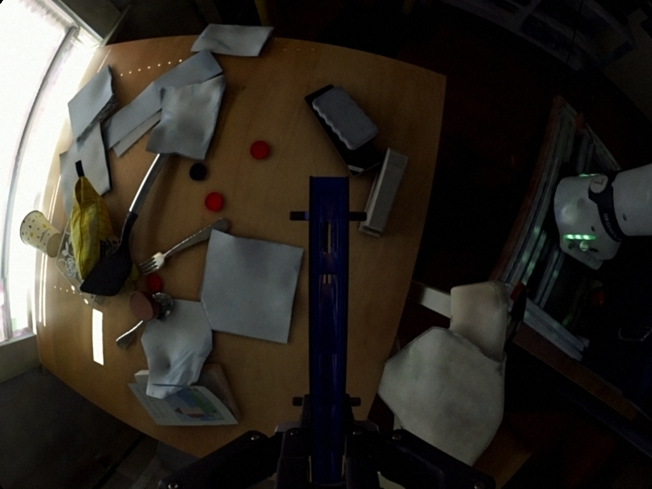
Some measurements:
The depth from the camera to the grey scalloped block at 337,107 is 0.40 m.
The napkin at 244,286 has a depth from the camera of 0.44 m.
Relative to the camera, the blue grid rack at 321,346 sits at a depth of 0.12 m.
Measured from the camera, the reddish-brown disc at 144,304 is 0.41 m away.
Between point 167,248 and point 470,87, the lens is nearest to point 167,248.
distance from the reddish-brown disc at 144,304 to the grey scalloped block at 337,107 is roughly 0.46 m
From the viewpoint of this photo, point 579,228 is 0.36 m away.
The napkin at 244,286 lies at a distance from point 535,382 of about 1.63 m.
